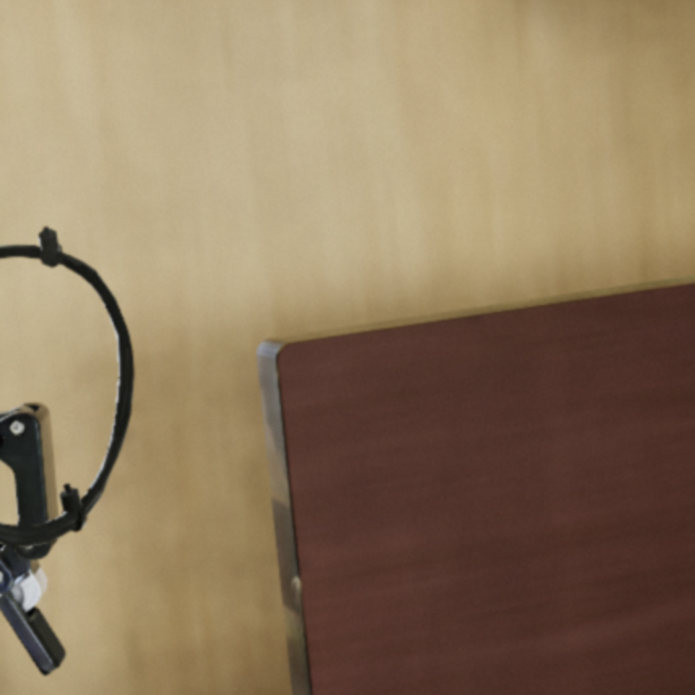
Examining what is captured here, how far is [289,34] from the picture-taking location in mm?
1060

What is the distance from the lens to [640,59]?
1.126 m

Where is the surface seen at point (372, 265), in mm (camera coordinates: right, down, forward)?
(13, -43, 1089)

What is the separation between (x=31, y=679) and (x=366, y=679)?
0.693 ft

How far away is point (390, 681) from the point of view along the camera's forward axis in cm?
93.5

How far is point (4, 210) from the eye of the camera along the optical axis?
40.24 inches

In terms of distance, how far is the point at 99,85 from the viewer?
3.381 feet

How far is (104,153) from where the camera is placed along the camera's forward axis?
1035 mm

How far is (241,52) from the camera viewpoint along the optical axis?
1053 millimetres

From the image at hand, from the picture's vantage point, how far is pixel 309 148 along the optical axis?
3.512 ft

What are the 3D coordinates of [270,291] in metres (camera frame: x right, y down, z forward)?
(-0.040, -0.029, 1.072)

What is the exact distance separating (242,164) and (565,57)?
0.612ft

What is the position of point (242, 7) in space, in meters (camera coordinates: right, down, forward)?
(-0.053, -0.171, 1.050)

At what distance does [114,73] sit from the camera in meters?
1.032
